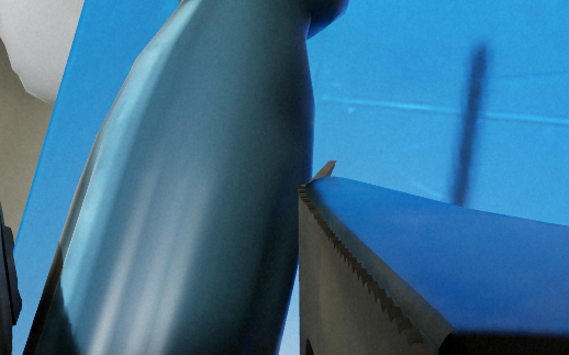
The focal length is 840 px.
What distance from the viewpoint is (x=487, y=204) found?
0.263 metres

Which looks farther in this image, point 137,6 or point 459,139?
point 137,6

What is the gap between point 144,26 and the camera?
1.001 ft

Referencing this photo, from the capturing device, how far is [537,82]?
27.7cm

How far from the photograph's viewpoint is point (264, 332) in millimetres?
77

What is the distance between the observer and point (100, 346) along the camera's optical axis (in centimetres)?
7.0

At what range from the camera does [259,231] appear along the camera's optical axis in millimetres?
76

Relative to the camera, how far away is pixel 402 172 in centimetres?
27.1

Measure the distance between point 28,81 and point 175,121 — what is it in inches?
23.83

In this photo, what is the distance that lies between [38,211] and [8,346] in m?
0.213

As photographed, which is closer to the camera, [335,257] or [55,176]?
[335,257]

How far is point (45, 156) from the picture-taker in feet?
0.950

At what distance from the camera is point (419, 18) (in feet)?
0.959

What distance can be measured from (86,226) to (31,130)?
686 millimetres

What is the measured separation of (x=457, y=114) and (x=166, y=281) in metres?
0.218

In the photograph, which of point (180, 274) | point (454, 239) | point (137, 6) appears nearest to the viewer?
point (454, 239)

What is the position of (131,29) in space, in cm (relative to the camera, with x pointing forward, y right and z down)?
(30.5, -5.6, -5.4)

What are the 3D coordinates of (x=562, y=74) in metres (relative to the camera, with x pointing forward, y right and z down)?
(0.277, 0.093, -0.034)

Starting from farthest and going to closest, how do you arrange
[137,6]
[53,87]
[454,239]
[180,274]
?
[53,87]
[137,6]
[180,274]
[454,239]

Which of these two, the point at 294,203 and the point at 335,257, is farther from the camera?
the point at 294,203

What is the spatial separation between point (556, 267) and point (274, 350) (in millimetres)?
55

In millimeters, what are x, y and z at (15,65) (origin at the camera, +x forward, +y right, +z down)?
(636, -202, -84)
